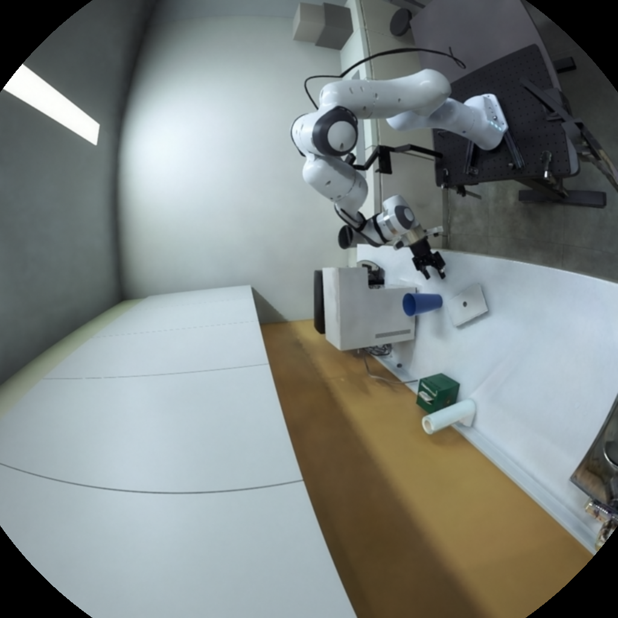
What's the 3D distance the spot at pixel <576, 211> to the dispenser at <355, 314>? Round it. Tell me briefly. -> About 53 in apart.
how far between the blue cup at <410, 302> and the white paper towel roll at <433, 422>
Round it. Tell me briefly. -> 18 in or so.
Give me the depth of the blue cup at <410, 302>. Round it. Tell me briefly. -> The depth is 38 in.
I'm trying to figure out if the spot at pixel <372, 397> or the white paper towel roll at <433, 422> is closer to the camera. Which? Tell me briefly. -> The white paper towel roll at <433, 422> is the nearer one.
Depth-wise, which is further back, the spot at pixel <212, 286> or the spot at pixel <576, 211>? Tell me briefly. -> It would be the spot at pixel <212, 286>.
